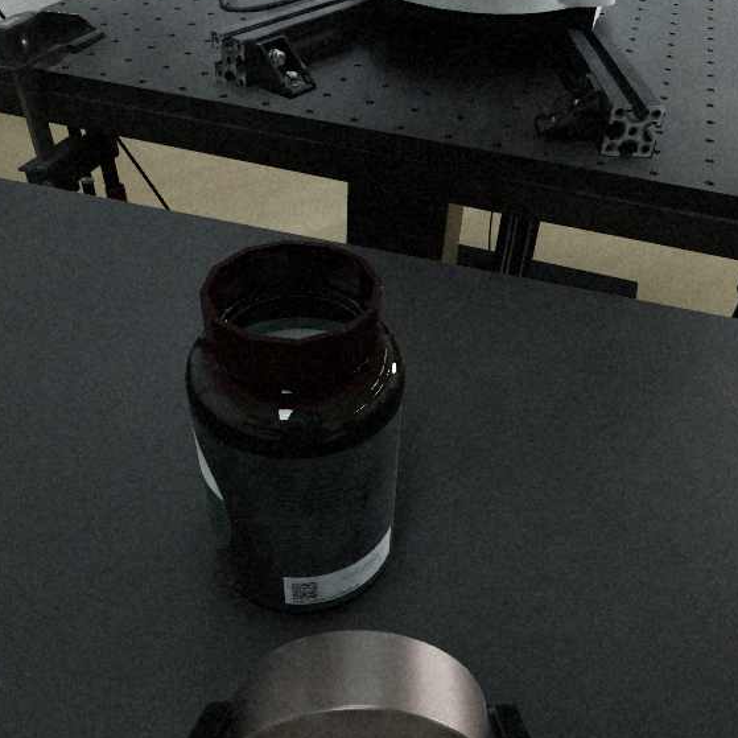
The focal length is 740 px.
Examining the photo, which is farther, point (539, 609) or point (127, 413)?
point (127, 413)

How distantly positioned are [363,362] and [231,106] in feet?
1.076

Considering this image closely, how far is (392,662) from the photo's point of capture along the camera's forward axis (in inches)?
5.46

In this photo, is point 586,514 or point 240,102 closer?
point 586,514

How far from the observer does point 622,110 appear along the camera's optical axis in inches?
16.43

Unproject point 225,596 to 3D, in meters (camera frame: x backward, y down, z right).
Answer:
(-0.254, 0.079, -0.050)

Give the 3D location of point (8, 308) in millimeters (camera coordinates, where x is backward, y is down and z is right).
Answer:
(-376, -31, -183)

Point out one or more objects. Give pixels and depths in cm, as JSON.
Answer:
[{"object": "bottle", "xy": [299, 399], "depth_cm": 19.2}]

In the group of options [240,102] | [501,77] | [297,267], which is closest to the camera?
[297,267]

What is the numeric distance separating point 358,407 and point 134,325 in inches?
8.25

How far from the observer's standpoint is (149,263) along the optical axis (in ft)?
1.347

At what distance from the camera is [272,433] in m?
0.190

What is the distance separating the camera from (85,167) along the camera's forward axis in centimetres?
57.4

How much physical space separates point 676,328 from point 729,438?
3.07 inches

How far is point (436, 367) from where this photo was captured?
1.146 ft

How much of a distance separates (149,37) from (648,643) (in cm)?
53.1

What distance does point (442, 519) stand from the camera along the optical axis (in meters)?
0.282

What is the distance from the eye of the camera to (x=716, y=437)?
31.9 centimetres
